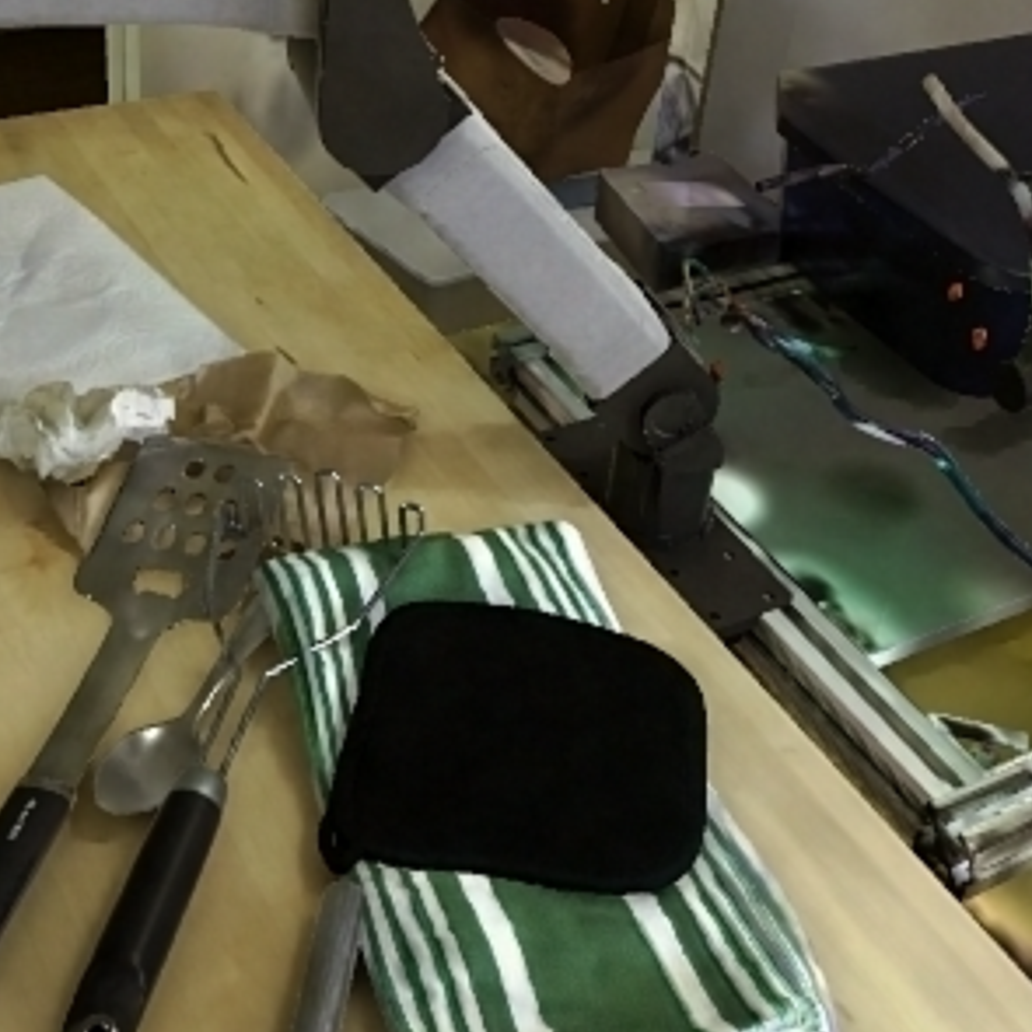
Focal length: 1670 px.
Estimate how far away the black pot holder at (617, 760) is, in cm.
77.0
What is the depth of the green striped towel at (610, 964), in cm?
69.2
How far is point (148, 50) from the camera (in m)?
2.692
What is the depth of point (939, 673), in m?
0.984
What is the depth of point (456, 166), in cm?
81.6
